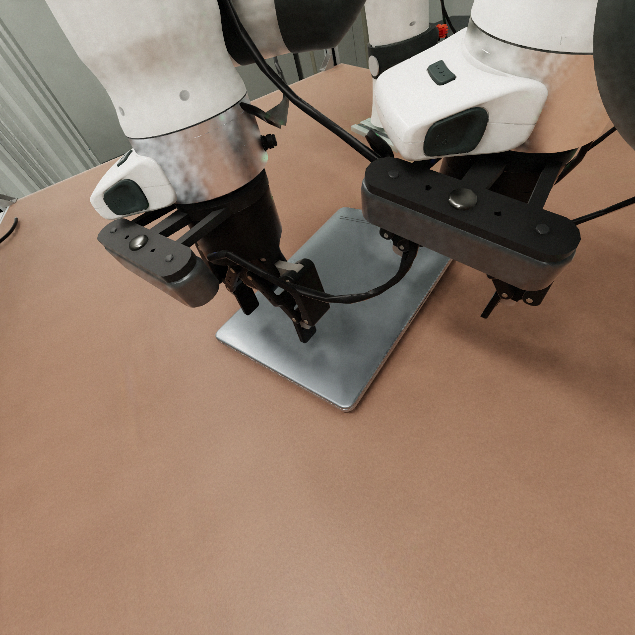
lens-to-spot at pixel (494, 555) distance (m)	0.243
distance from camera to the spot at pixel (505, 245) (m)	0.176
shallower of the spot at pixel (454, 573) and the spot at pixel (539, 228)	spot at pixel (539, 228)
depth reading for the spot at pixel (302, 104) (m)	0.225
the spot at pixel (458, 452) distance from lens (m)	0.293
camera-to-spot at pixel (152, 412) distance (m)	0.399
